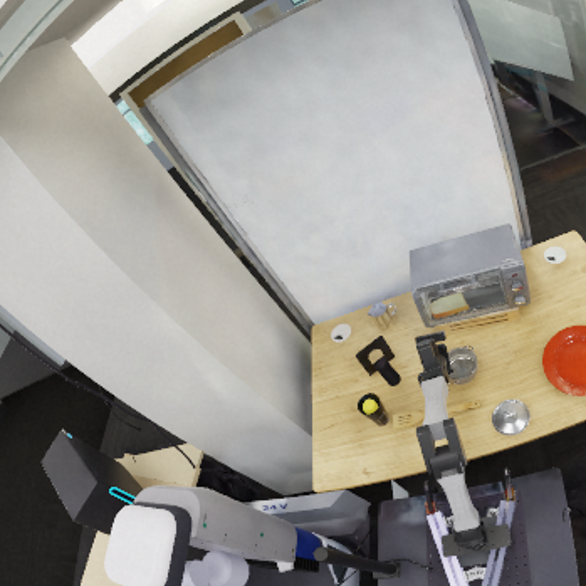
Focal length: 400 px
Query: If I'm looking through this camera, how far away is the spot at pixel (512, 413)? Measure in centimetres. Tell me briefly.
Result: 105 cm, roughly.
Query: Would you say the wooden slotted stand @ (486, 318) lies more than 240 cm from where the camera is?
Result: No.
Query: does the silver pot lid @ (504, 418) exceed 300 cm in distance from the camera
Result: No.
